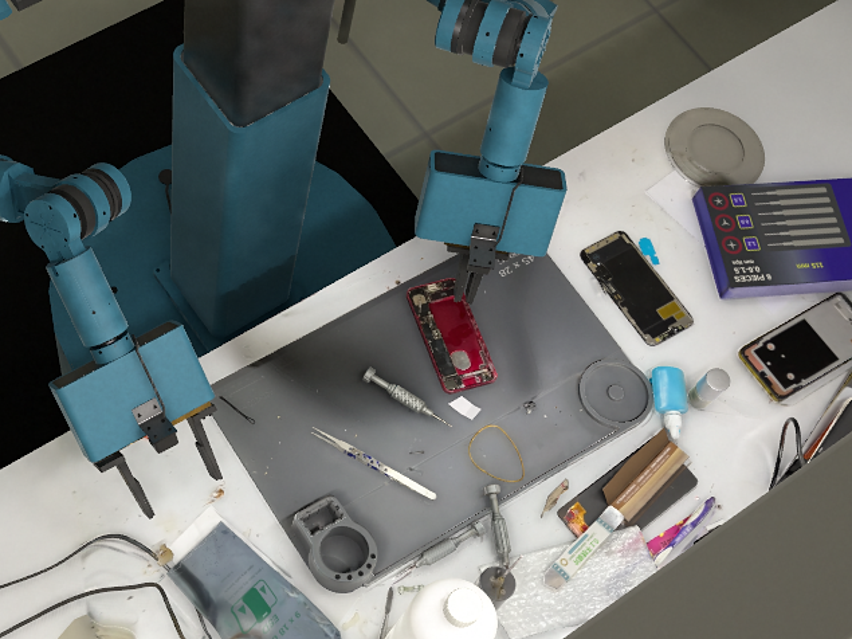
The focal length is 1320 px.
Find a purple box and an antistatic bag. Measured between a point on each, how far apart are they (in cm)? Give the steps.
Purple box: pixel (820, 214), depth ≈ 159.4 cm
Antistatic bag: pixel (246, 604), depth ≈ 137.8 cm
Difference in the image plane ≈ 81.7 cm
Depth difference = 159.4 - 137.8 = 21.6 cm
Straight-line distance = √(difference in the image plane² + depth difference²) = √(81.7² + 21.6²) = 84.5 cm
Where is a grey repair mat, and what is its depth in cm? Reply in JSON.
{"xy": [585, 372], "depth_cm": 151.4}
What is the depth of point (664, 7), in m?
2.698
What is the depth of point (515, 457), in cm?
147.6
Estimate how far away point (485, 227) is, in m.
1.393
